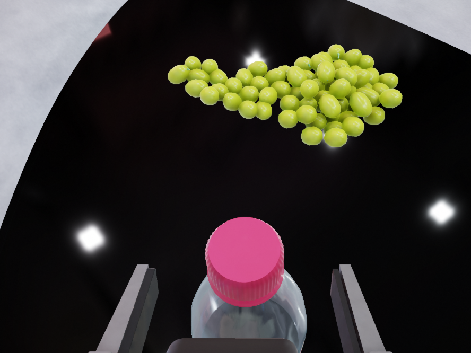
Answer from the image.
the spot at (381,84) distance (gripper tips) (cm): 39.8
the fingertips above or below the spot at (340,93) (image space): below
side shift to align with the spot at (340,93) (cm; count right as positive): 9.6
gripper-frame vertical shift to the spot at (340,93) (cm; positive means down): 1.9
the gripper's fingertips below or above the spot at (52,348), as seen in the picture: above
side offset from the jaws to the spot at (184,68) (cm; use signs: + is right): -7.8
